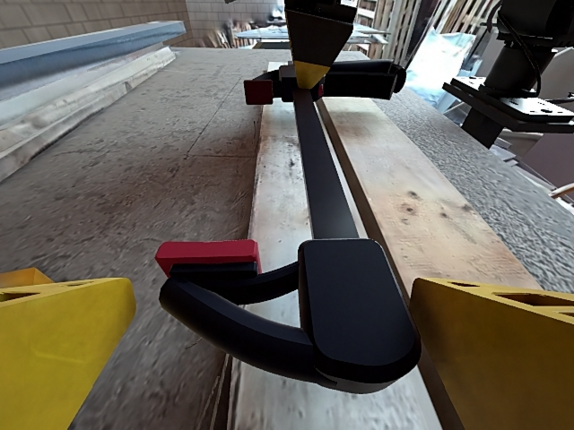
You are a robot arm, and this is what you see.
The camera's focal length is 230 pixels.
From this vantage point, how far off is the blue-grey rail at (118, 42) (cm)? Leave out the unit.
42.5
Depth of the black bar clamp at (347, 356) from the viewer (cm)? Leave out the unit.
5.7
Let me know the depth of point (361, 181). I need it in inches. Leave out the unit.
7.7
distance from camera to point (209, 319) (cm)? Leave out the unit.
6.5
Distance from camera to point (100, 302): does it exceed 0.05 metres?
Yep.
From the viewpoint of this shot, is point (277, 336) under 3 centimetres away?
Nope.
